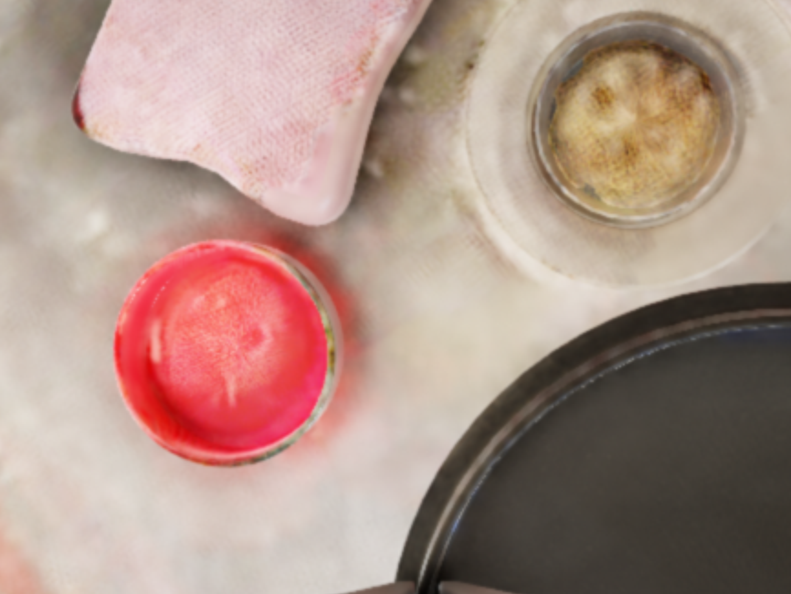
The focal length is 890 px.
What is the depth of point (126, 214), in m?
0.23
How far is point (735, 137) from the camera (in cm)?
21.6
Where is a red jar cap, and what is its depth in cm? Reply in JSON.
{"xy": [242, 333], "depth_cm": 22.9}
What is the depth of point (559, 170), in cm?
22.8
